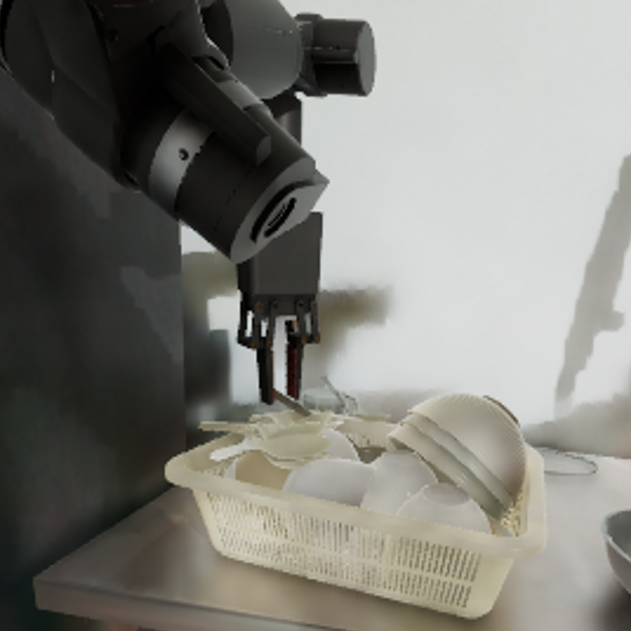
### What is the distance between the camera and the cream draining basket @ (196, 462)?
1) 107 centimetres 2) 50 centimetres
2)

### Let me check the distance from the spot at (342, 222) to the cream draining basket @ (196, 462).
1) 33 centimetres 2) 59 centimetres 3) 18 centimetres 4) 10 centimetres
2)

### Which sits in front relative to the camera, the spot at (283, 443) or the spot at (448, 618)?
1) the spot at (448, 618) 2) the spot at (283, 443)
1)

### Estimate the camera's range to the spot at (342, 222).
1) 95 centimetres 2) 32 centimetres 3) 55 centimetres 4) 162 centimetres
1)

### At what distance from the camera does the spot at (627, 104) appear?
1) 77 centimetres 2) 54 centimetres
1)

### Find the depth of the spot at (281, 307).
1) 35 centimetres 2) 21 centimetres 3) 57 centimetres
3)

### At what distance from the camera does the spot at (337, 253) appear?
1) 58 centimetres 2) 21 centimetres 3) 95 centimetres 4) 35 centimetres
3)

